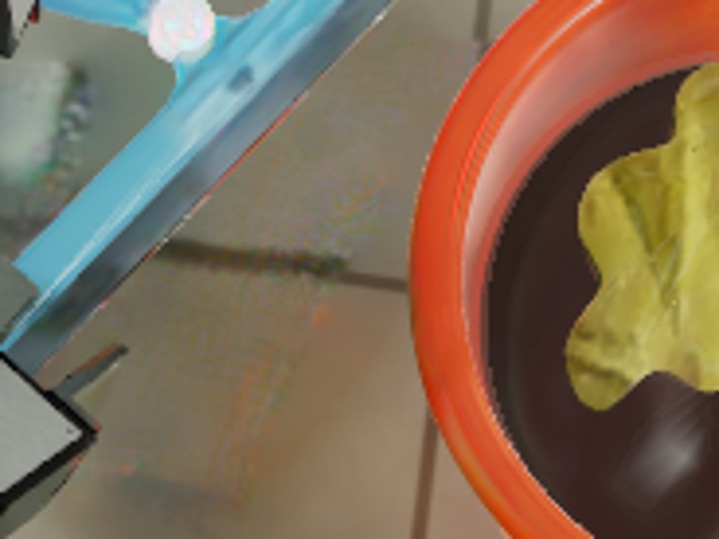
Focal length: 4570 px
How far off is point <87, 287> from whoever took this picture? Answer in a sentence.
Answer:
The estimated depth of point <87, 287> from the camera is 197 cm.
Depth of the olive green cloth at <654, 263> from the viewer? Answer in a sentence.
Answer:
In this image, the depth of the olive green cloth at <654, 263> is roughly 199 cm.
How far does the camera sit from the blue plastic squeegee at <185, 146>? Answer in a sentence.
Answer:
In this image, the depth of the blue plastic squeegee at <185, 146> is roughly 199 cm.
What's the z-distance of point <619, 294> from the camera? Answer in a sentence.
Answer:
Point <619, 294> appears at a camera distance of 200 cm.
